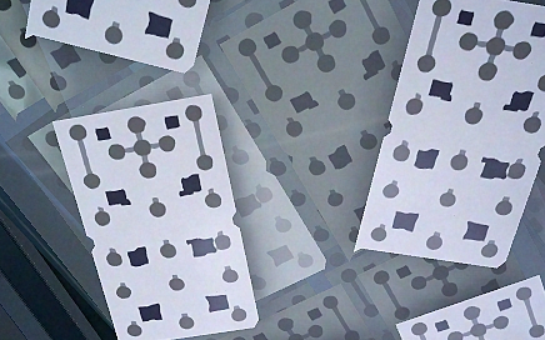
| sensor-to-spot at pixel (418, 58) distance | 0.21 m. |
| the clear backing sheet at (279, 110) depth from viewpoint | 0.22 m. |
| measured depth of the white dotted sheet at (464, 138) | 0.22 m. |
| the spot at pixel (455, 205) range from camera | 0.23 m. |
